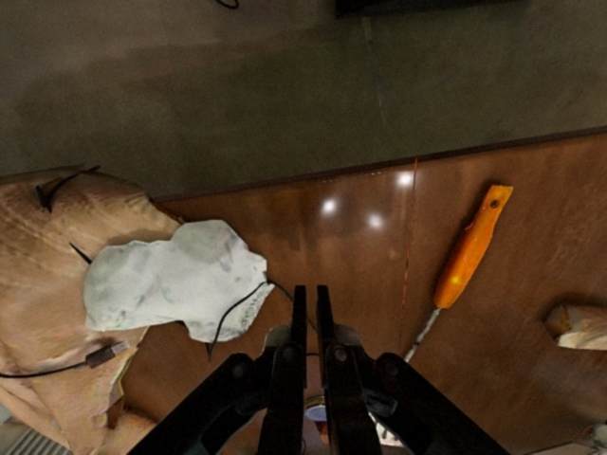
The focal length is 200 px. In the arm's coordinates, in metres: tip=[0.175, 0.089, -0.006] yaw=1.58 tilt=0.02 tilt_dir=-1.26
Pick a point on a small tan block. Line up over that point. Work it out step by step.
Small tan block: at (593, 334)
Spot straight below the gripper: (310, 255)
Offset right in the picture ≈ 0.227 m
Offset up in the picture ≈ -0.053 m
Picture right, in the arm's axes = (cos(yaw), sin(yaw)) = (cos(1.58), sin(1.58)) = (-0.009, 1.000)
Picture up, in the arm's axes = (-sin(yaw), cos(yaw)) = (-1.000, -0.009)
Move = offset right × picture right + offset up × picture up = 0.227 × (-0.009, 1.000) + (-0.053) × (-1.000, -0.009) = (0.051, 0.227) m
New position = tip + move = (0.175, 0.089) + (0.051, 0.227) = (0.226, 0.316) m
Length of the move = √(0.051² + 0.227²) = 0.233 m
Lined up before moving (within 0.02 m)? 0.233 ≥ 0.02, so no
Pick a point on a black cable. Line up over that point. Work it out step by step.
Black cable: at (102, 354)
Spot straight below the gripper: (310, 255)
Offset right in the picture ≈ -0.202 m
Offset up in the picture ≈ -0.106 m
Picture right, in the arm's axes = (cos(yaw), sin(yaw)) = (cos(1.58), sin(1.58)) = (-0.009, 1.000)
Picture up, in the arm's axes = (-sin(yaw), cos(yaw)) = (-1.000, -0.009)
Move = offset right × picture right + offset up × picture up = -0.202 × (-0.009, 1.000) + (-0.106) × (-1.000, -0.009) = (0.108, -0.201) m
New position = tip + move = (0.175, 0.089) + (0.108, -0.201) = (0.283, -0.112) m
Length of the move = √(0.108² + (-0.201)²) = 0.228 m
Lined up before moving (within 0.02 m)? 0.228 ≥ 0.02, so no
